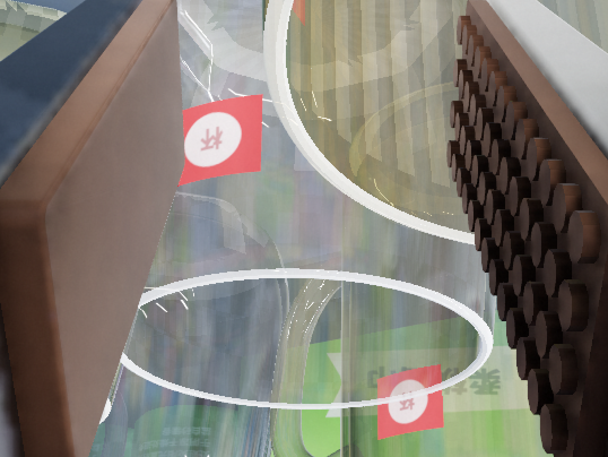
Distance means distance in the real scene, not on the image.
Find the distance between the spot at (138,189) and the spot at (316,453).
14.5 in
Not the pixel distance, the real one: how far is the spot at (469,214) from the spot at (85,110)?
1.6 in
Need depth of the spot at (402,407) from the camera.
8.2 in
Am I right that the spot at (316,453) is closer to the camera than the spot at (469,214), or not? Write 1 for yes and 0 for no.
0
